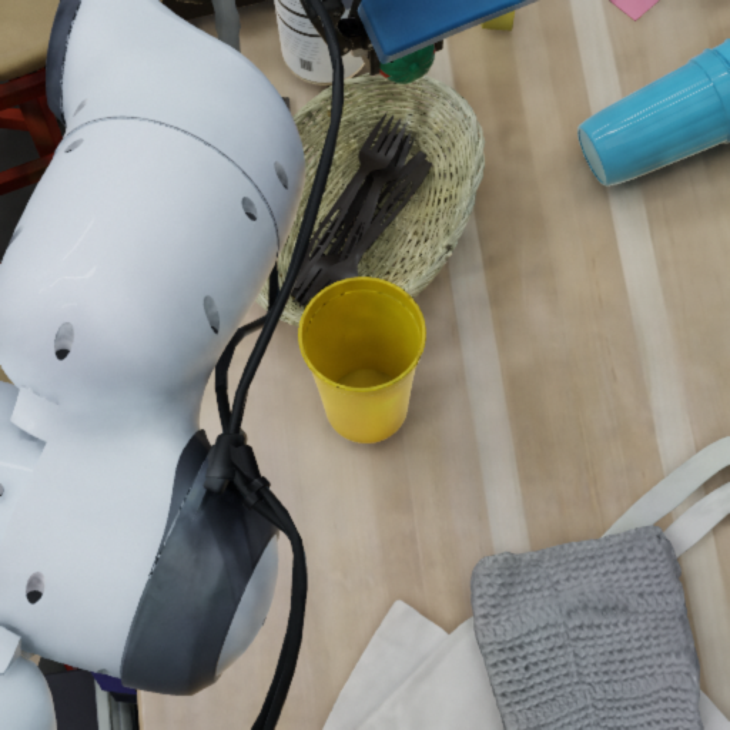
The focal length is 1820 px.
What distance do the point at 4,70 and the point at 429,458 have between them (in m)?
0.64

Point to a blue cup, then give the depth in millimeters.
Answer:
(697, 97), 1373 millimeters

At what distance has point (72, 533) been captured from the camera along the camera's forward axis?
0.75m

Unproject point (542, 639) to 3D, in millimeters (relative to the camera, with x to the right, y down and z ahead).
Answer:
(121, 187, 1240)

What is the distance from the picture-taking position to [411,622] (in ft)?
4.15

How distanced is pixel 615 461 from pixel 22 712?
0.66 metres

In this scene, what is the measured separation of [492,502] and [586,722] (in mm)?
177

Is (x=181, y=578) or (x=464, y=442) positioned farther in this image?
(x=464, y=442)

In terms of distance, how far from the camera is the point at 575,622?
4.093ft

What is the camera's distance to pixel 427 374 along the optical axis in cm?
135.6

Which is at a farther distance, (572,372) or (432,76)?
(432,76)

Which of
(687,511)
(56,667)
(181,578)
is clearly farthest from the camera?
(56,667)

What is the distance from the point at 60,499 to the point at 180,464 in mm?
52

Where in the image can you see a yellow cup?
[369, 361]

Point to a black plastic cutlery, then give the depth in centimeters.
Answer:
(381, 160), 141.0 centimeters

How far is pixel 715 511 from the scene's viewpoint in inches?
51.04

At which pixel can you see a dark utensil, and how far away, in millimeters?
(372, 203), 1389 millimeters

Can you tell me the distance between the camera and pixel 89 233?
743 millimetres

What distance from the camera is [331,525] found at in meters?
1.31

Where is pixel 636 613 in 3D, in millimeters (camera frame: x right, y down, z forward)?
(187, 171, 1250)

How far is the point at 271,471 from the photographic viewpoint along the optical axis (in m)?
1.33
